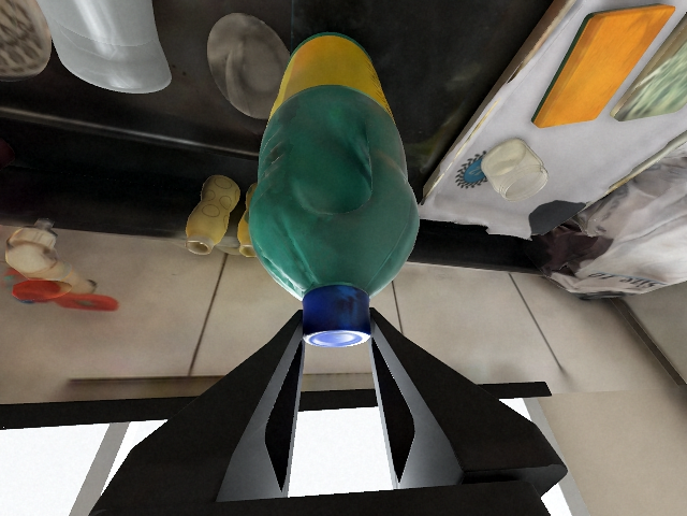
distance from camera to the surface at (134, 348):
27.4 cm.
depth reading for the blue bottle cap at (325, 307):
9.4 cm.
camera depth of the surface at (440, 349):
36.5 cm.
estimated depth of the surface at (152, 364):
26.9 cm.
